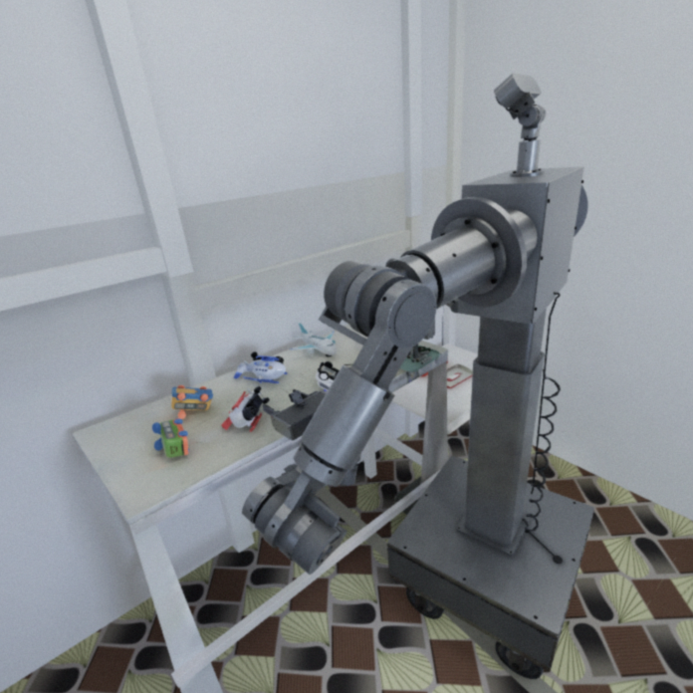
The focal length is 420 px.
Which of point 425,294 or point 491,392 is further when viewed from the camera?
point 491,392

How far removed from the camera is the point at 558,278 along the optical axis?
103.7cm

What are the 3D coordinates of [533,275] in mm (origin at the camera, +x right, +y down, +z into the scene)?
(386, -147, 875)

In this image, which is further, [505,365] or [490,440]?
[490,440]

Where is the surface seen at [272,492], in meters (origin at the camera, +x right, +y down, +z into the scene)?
(-0.123, 0.242, 0.687)

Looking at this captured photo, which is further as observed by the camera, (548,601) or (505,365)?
(548,601)

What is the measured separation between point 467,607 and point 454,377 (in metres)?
1.064

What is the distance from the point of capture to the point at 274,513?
25.55 inches

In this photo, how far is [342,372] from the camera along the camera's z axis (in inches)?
25.77

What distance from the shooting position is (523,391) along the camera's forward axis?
3.557ft

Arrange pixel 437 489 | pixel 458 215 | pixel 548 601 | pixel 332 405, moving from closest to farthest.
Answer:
pixel 332 405
pixel 458 215
pixel 548 601
pixel 437 489

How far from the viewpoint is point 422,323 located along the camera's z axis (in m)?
0.680

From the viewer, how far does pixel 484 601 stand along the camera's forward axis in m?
1.212

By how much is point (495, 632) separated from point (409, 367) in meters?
0.839

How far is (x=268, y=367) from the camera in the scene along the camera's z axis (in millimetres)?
1472

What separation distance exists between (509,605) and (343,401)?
958 millimetres

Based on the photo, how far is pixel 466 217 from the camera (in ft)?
2.608

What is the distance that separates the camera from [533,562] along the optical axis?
4.223ft

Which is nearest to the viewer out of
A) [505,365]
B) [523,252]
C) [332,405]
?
[332,405]

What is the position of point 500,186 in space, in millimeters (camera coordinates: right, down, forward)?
(307, -319, 846)

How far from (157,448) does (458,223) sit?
38.62 inches

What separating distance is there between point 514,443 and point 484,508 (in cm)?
28.9

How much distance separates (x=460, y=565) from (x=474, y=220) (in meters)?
1.052
